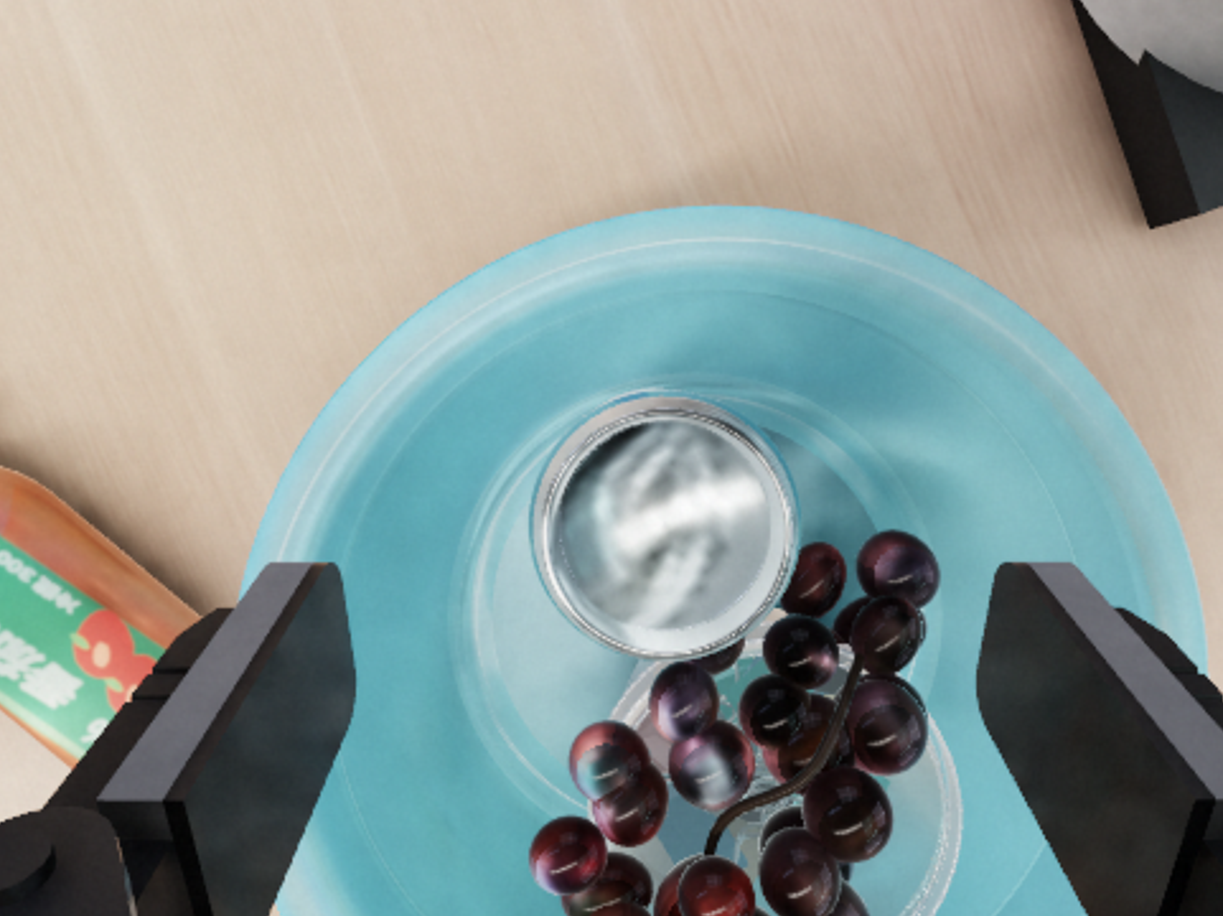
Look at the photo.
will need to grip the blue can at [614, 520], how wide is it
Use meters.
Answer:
0.05 meters.
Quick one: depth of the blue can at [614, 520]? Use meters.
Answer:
0.17 meters.
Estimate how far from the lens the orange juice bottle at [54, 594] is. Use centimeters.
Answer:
24 centimeters.
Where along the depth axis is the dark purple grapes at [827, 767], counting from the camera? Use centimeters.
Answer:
20 centimeters.
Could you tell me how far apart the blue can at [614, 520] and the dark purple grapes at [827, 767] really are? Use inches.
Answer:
3 inches.
